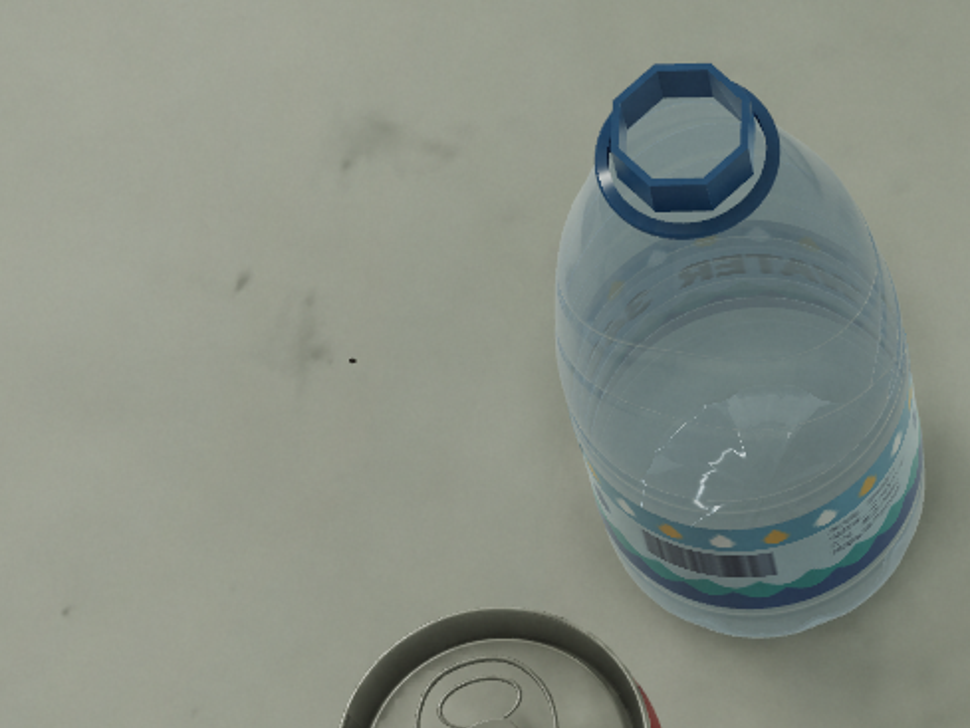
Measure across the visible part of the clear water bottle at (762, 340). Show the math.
Actual span: about 6.4 cm
Endpoints: (561, 381), (900, 313)
Apparent span = sqrt((900 - 561)^2 + (381 - 313)^2) = 346 px
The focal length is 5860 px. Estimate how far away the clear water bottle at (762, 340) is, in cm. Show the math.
Distance = focal length * actual span / apparent span = 5860 * 6.4 / 346 = 108.4 cm
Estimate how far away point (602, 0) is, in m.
1.213
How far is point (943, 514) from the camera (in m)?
1.158
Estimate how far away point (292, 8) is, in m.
1.219
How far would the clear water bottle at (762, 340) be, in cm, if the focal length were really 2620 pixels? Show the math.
Distance = focal length * actual span / apparent span = 2620 * 6.4 / 346 = 48.5 cm
